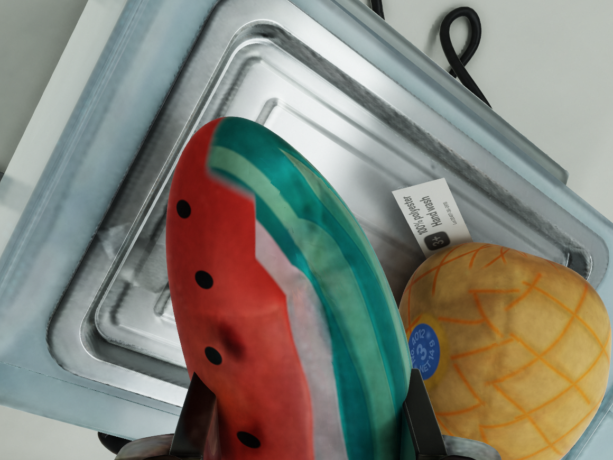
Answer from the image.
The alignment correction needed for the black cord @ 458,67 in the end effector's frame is 110 millimetres to the right and 58 millimetres up.
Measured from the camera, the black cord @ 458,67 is 441 millimetres away.
